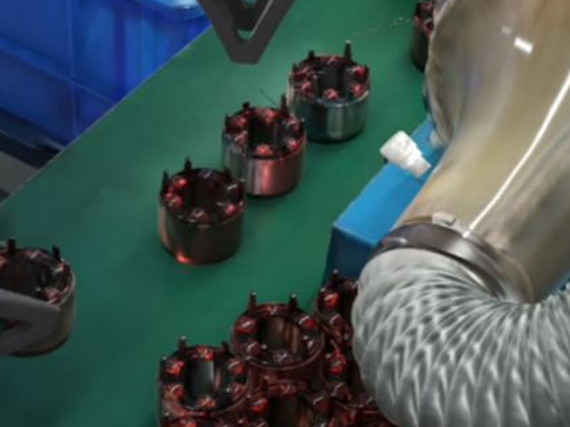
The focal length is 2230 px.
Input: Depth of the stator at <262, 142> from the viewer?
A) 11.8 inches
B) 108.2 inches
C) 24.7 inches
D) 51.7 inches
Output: D
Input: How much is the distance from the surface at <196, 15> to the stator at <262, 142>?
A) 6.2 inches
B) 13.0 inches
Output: A
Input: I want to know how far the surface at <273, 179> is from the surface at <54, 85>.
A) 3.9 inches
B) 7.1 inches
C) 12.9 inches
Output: C
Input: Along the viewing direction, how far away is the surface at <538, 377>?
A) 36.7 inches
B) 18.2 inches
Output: A
